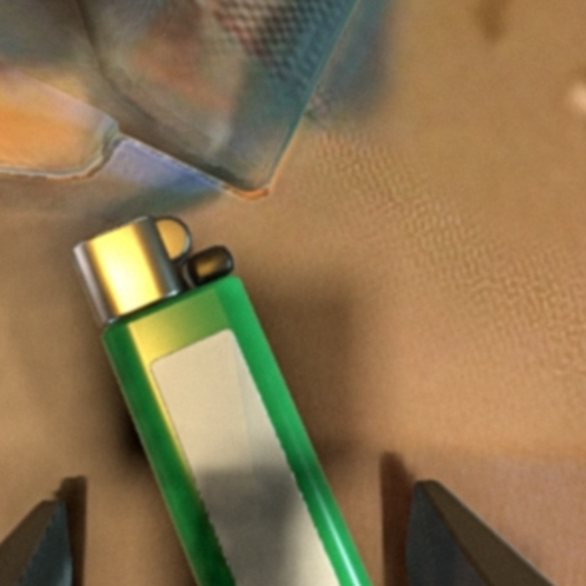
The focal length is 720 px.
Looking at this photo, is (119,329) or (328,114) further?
(328,114)

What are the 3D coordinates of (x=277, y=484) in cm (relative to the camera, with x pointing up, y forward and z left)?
(-2.6, 10.3, 0.2)

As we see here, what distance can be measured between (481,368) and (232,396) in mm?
45

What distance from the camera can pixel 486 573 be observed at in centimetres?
7.5

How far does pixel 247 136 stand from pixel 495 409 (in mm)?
60

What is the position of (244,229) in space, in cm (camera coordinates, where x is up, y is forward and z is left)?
(1.1, 11.8, 0.8)

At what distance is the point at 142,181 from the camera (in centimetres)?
11.5

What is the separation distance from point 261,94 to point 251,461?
0.05 meters

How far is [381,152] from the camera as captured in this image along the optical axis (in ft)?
0.41

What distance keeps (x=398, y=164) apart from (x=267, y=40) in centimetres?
3.3

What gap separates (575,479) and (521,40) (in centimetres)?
7.6

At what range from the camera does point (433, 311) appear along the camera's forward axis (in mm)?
123

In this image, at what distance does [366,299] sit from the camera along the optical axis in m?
0.12

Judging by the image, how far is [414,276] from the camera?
12.3 cm

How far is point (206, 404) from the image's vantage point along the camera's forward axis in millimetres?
102

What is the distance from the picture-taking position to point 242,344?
0.10 m

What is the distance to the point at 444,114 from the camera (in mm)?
127

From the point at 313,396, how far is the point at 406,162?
0.140 feet

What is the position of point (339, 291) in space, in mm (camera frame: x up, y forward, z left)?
(1, 120, -7)
